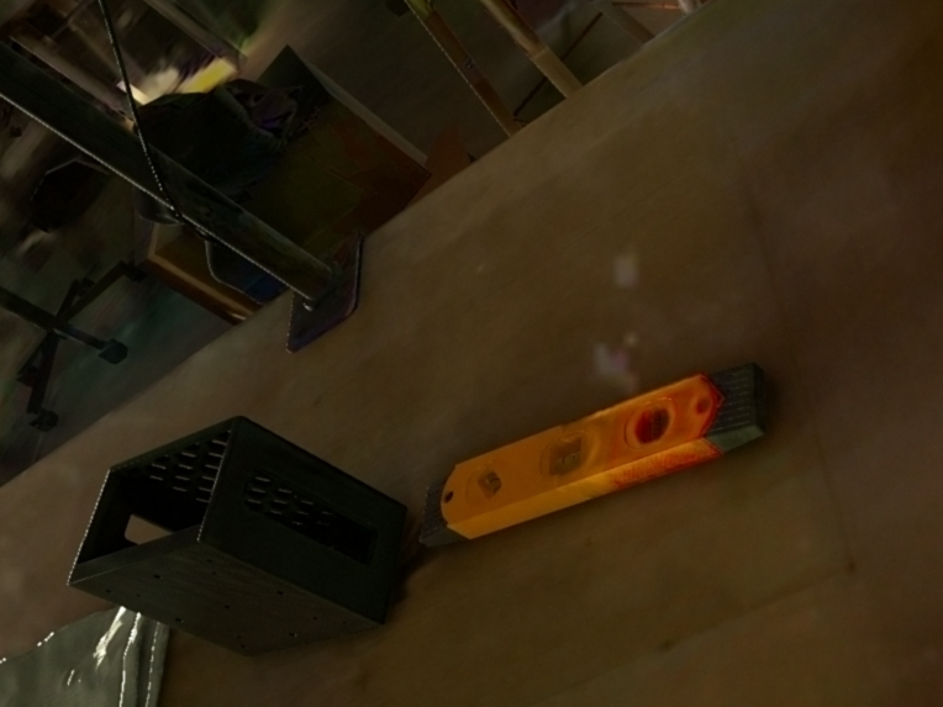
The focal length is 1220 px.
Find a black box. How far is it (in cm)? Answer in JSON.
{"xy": [285, 600], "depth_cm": 70.7}
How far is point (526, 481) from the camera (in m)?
0.683
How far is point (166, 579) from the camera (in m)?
0.696
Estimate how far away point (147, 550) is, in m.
0.677
